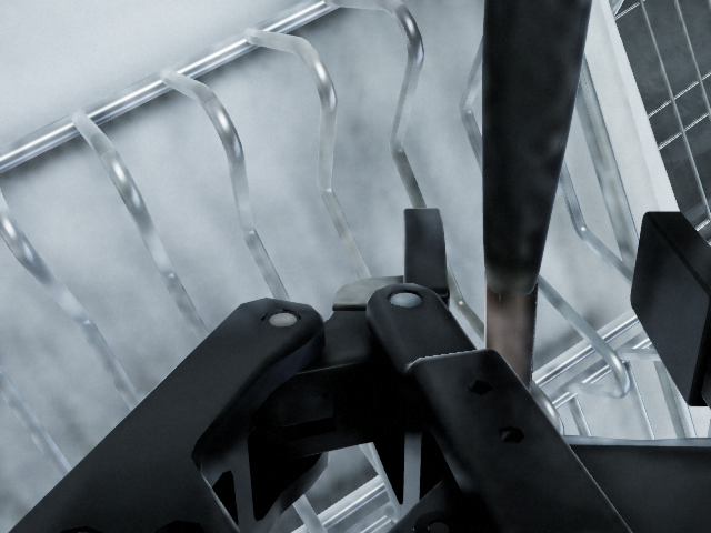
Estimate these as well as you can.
Using depth, how far is the metal dish rack at column 54, row 136 from the metal spoon at column 526, row 172? Round it. Approx. 4 inches.
Using depth, how far is the spot at pixel column 213, row 147 from the spot at pixel column 406, row 303? Round it. Approx. 5 inches.
Using depth, how far is the spot at pixel column 318, row 289 from the spot at pixel column 686, row 350? Round it. Approx. 5 inches.
Using depth, how far is the spot at pixel column 562, row 122 from the spot at pixel column 243, row 220? Round it. Approx. 3 inches.
Which one's nearer, the spot at pixel column 406, row 303 or the metal spoon at column 526, row 172? The spot at pixel column 406, row 303.
the depth at the spot at pixel column 562, row 122? Round it. Approx. 7 inches.
Tell me the distance from the viewpoint to the spot at pixel column 686, row 350. Round it. Approx. 5 inches.
